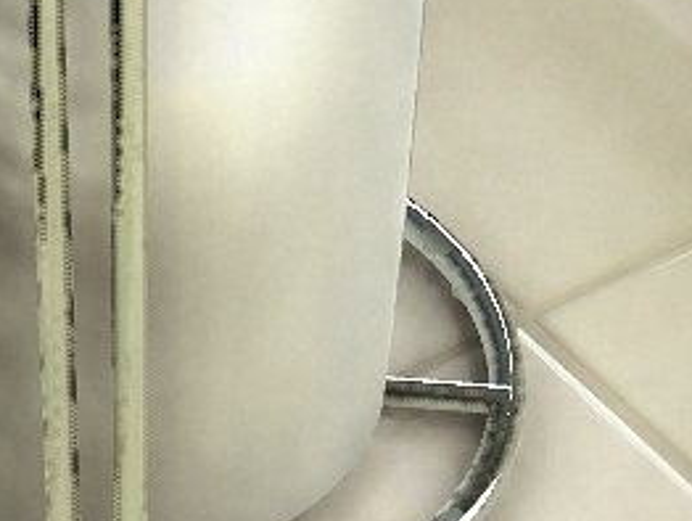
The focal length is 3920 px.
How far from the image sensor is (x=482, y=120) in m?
0.700

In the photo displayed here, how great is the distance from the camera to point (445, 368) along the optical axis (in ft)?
2.136

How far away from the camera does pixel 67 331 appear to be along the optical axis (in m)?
0.547

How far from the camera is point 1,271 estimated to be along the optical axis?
0.570m

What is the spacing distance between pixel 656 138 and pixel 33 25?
21.0 cm

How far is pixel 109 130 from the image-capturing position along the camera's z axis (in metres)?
0.546

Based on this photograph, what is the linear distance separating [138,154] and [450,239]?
0.147 metres

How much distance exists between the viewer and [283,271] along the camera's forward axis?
57.4 cm

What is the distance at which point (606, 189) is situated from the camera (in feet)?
2.251

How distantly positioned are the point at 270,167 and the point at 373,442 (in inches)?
3.61

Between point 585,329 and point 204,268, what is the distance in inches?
4.38

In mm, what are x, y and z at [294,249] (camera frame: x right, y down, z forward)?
(-8, -2, 572)

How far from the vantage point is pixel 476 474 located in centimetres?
62.1

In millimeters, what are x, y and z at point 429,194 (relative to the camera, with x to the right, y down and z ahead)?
(14, -12, 684)
